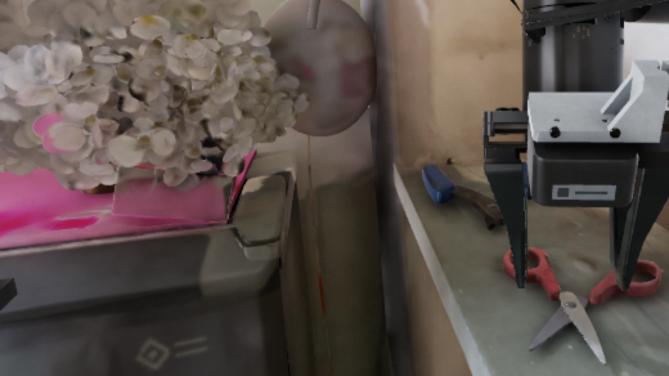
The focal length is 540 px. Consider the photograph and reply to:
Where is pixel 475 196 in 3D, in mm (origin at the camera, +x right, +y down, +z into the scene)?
(127, 8, 473)

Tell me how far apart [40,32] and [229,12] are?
0.17m

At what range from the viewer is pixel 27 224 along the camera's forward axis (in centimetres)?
70.0

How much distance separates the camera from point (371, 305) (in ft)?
3.55

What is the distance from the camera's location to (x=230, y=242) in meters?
0.60

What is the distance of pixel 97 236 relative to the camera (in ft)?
2.11

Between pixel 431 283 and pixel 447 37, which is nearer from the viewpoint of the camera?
pixel 447 37

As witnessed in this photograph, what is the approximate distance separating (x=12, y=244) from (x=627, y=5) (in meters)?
0.63

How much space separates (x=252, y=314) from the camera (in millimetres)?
577

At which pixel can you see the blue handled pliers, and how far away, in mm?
(445, 187), 491 mm

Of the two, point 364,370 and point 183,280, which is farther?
point 364,370

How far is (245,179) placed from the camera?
2.638 ft

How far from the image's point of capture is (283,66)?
705 millimetres

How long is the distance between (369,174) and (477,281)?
0.64 m

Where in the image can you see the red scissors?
(544,274)

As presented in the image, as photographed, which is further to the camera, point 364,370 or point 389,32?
point 364,370

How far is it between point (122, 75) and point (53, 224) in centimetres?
22.9

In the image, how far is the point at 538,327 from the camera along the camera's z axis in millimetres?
303

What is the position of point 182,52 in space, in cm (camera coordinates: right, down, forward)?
(-12.8, -12.1, 50.2)
